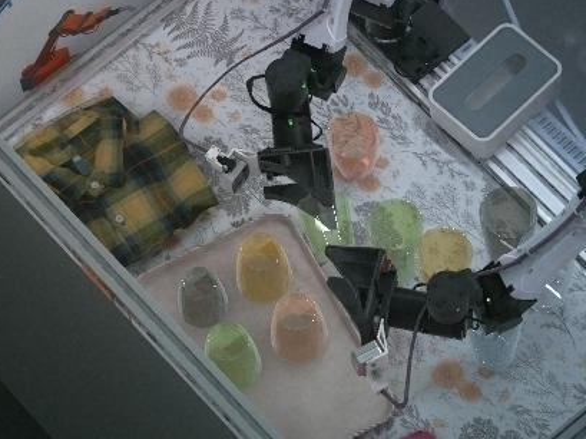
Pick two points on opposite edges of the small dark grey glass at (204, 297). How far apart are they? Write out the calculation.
Physical size: about 7.6 cm
Opposite edges: (178, 297), (227, 297)
Apparent size = 227 - 178 = 49 px
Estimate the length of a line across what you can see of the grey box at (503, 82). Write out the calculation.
Physical size: about 19.0 cm
Opposite edges: (449, 133), (541, 47)
Apparent size = sqrt((541 - 449)^2 + (133 - 47)^2) = 126 px
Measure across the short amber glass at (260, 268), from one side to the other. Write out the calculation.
Physical size: about 8.1 cm
Opposite edges: (236, 268), (290, 268)
Apparent size = 290 - 236 = 54 px
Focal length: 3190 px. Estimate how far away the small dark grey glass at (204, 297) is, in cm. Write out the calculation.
Distance = focal length * physical size / apparent size = 3190 * 7.6 / 49 = 494.8 cm
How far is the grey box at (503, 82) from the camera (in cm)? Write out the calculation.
Distance = focal length * physical size / apparent size = 3190 * 19.0 / 126 = 481.0 cm
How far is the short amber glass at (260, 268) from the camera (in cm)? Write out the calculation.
Distance = focal length * physical size / apparent size = 3190 * 8.1 / 54 = 478.5 cm
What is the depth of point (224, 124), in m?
4.863
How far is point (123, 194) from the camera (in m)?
4.786
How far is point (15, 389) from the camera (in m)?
4.741
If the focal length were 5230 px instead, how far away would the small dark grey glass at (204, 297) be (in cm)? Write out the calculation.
Distance = focal length * physical size / apparent size = 5230 * 7.6 / 49 = 811.2 cm
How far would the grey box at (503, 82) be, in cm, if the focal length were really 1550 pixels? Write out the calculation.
Distance = focal length * physical size / apparent size = 1550 * 19.0 / 126 = 233.7 cm
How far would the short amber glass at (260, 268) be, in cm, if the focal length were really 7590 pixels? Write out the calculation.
Distance = focal length * physical size / apparent size = 7590 * 8.1 / 54 = 1138.5 cm
